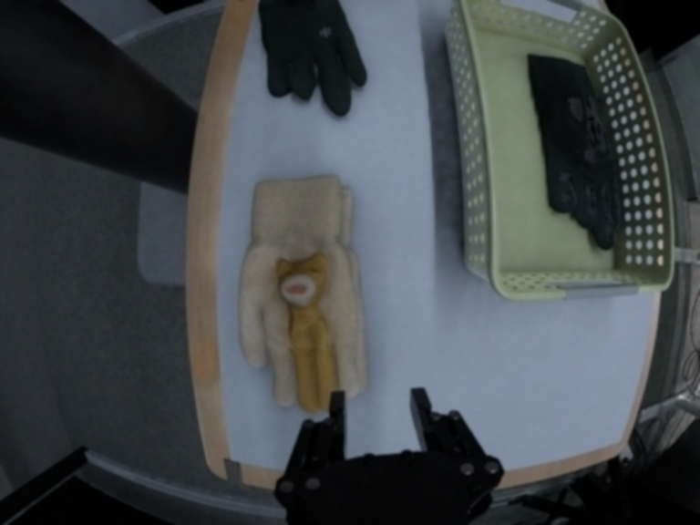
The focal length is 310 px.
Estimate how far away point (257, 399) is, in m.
0.271
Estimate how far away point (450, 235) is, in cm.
25.7
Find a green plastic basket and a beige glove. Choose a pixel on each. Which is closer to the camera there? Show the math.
Green plastic basket: pixel (509, 192), depth ≈ 25.0 cm
Beige glove: pixel (318, 329), depth ≈ 22.2 cm
Comparison: 22.2 < 25.0
Closer: beige glove
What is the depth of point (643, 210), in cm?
19.9
